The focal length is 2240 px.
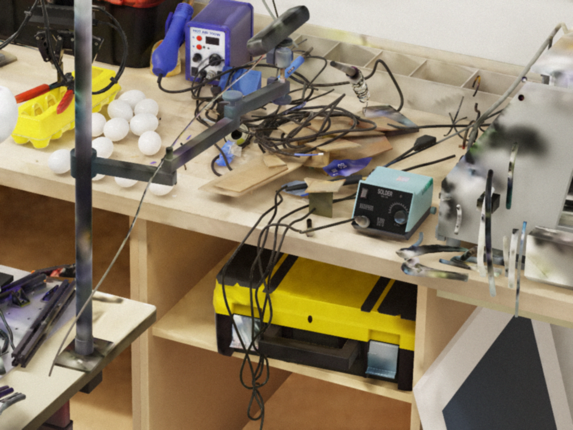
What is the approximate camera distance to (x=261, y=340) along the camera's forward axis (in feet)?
13.910

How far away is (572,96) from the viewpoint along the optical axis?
386.6cm

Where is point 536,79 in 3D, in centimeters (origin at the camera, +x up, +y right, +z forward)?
(28.2, 52.1, 466.8)

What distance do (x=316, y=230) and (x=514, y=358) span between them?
62.1 centimetres

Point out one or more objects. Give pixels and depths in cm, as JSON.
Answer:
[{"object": "blue hot air gun handle", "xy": [170, 42], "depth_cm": 469.8}, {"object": "light blue soldering station", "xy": [396, 201], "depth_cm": 412.9}]

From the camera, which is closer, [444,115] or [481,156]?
[481,156]

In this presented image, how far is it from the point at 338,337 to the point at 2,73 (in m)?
1.029

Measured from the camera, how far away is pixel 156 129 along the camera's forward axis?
455.2 centimetres

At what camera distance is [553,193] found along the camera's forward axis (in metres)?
3.958

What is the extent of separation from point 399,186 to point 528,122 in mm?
344

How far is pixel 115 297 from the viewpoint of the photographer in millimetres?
3982

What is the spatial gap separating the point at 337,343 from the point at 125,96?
0.725 meters

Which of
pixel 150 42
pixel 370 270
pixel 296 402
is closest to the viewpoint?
pixel 370 270

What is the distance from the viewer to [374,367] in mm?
4253

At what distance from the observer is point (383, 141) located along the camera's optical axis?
175.78 inches

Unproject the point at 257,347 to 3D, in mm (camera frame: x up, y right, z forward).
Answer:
(-256, -57, 4317)

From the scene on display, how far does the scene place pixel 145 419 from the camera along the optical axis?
4.539 meters

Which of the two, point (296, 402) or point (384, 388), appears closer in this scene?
point (384, 388)
